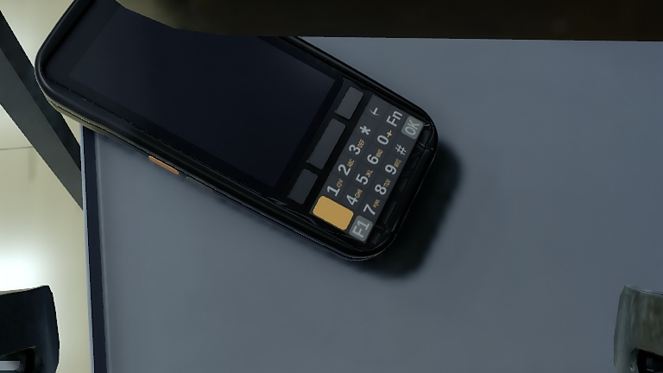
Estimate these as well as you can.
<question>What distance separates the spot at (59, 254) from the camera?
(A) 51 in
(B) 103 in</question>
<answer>(A) 51 in</answer>
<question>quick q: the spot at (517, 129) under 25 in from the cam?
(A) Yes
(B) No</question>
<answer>(A) Yes</answer>
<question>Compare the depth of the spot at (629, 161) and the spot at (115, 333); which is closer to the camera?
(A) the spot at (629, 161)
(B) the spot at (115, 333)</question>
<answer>(B) the spot at (115, 333)</answer>
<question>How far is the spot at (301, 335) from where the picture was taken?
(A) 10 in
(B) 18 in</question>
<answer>(A) 10 in</answer>
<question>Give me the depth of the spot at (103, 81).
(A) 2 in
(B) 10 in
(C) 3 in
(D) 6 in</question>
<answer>(B) 10 in</answer>
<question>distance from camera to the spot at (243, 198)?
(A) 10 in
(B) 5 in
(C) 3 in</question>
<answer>(A) 10 in</answer>
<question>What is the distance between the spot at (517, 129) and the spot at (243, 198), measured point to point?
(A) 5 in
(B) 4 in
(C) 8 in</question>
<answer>(A) 5 in</answer>
